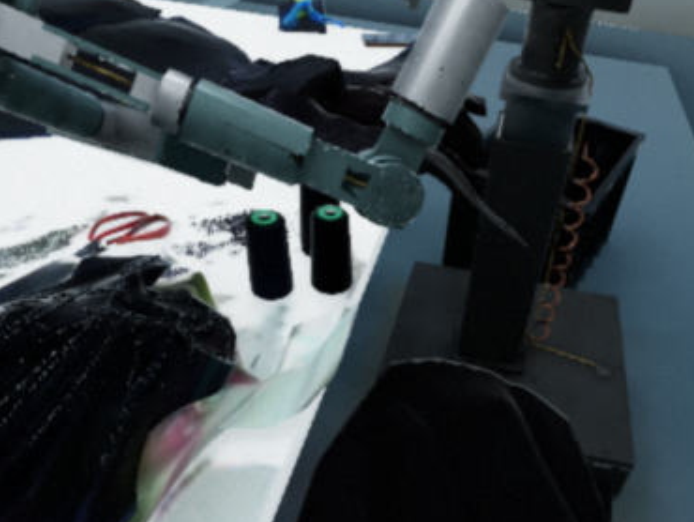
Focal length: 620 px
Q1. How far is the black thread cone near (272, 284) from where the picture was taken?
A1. That's 78.9 centimeters.

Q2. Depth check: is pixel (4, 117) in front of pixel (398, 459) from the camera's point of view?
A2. No.

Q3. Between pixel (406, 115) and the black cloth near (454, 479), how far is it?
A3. Around 55.6 centimeters.

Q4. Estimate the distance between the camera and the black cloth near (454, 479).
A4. Somewhere near 87.7 centimeters.

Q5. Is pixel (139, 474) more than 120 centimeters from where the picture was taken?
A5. No.

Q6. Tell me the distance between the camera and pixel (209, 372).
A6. 63.1 centimeters, roughly.

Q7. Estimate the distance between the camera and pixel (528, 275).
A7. Somewhere near 119.7 centimeters.

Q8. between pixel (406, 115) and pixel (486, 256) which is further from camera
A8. Pixel (486, 256) is the more distant one.

